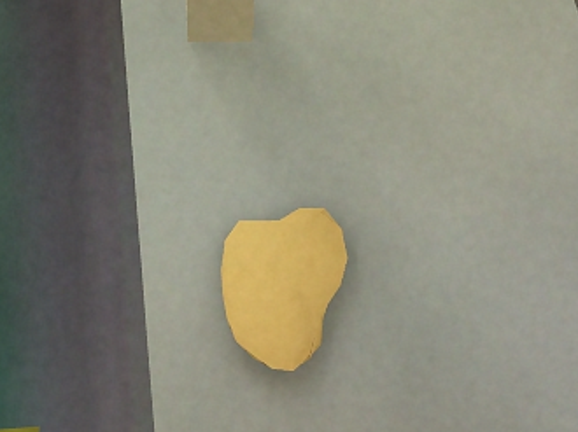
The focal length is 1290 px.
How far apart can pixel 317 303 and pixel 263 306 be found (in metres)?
0.026

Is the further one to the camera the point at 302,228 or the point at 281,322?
the point at 302,228

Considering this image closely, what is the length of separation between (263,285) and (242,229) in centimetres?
3.7

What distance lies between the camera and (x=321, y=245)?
0.629m

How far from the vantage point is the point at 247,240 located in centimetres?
63.0

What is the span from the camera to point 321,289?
2.016ft

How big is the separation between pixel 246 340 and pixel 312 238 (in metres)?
0.066

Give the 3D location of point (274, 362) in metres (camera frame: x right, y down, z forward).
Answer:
(-0.007, 0.067, 0.588)

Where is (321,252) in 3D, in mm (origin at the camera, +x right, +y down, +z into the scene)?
(16, 18, 626)

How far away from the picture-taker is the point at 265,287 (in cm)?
61.1

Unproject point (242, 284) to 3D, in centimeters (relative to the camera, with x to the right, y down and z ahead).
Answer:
(-2.2, 3.2, 61.4)

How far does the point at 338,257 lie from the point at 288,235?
0.092 ft

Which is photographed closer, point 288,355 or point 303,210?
point 288,355

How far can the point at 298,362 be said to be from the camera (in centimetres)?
59.0

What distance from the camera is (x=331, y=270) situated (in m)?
0.621

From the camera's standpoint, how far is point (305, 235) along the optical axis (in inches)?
24.93

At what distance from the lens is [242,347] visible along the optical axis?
0.596m

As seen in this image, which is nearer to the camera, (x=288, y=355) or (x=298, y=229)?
(x=288, y=355)

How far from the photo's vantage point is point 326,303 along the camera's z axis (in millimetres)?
612

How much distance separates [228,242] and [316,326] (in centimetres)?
6.4

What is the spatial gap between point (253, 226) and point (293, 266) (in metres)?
0.033
